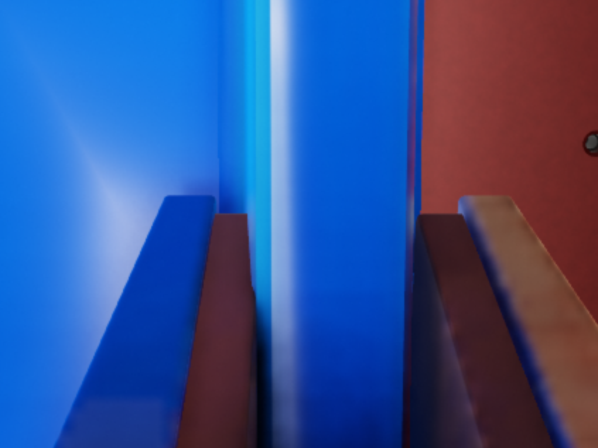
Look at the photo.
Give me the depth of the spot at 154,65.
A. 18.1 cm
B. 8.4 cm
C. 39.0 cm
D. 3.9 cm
B
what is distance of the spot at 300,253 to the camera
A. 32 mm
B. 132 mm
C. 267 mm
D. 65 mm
D
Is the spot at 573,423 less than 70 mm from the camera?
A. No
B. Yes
B
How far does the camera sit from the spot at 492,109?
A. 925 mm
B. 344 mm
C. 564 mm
C
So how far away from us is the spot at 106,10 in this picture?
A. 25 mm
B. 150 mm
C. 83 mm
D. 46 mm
C
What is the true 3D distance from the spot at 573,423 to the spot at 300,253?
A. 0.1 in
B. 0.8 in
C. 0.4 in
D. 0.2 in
B
